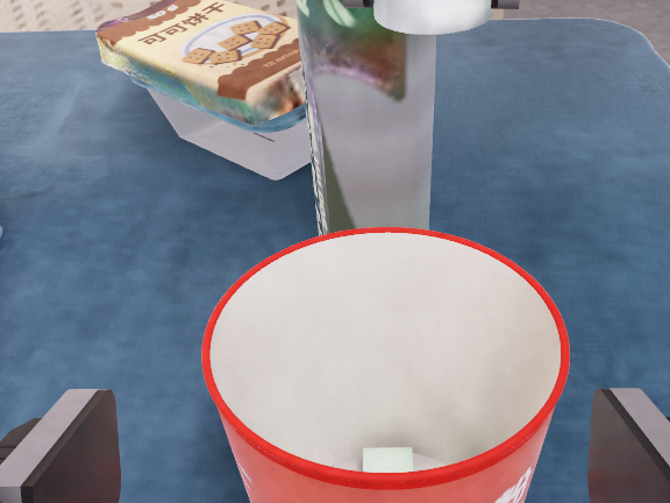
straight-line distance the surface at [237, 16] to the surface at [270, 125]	4.2 in.
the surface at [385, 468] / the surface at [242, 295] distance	3.9 in.
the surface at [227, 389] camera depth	10.8 in.
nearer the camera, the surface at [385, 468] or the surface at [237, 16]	The surface at [385, 468].
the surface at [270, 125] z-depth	19.6 in.
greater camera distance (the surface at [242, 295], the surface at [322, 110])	The surface at [322, 110].
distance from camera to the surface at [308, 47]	13.4 in.
